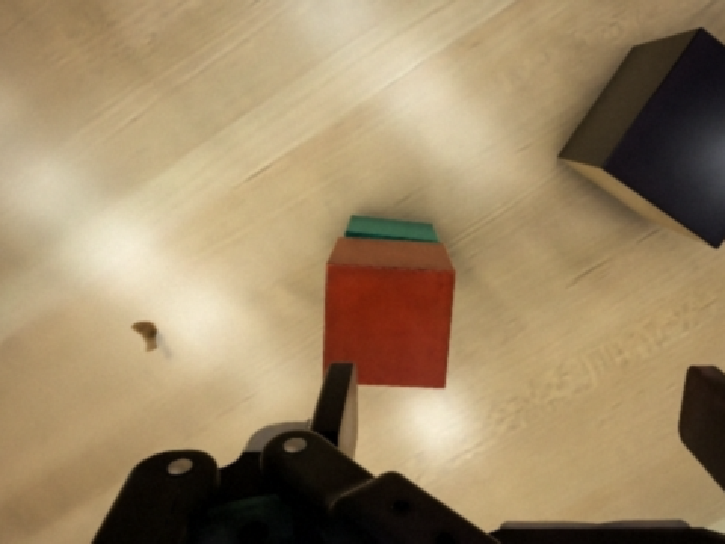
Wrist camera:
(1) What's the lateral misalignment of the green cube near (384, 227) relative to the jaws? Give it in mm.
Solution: left 41 millimeters
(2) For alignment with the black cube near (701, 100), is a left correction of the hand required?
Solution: nope
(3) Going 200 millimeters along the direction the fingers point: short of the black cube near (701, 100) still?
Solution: nope
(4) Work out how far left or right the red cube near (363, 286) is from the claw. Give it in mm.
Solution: left 47 millimeters
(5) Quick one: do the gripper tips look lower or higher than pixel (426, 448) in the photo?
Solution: higher
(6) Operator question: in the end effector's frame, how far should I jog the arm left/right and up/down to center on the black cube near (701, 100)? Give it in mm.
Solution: right 91 millimeters, up 76 millimeters
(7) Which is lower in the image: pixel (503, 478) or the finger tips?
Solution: pixel (503, 478)
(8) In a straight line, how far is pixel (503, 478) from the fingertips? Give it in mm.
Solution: approximately 220 millimeters
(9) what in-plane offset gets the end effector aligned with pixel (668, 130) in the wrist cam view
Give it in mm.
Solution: right 78 millimeters, up 64 millimeters
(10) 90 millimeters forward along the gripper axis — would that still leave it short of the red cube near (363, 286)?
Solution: nope
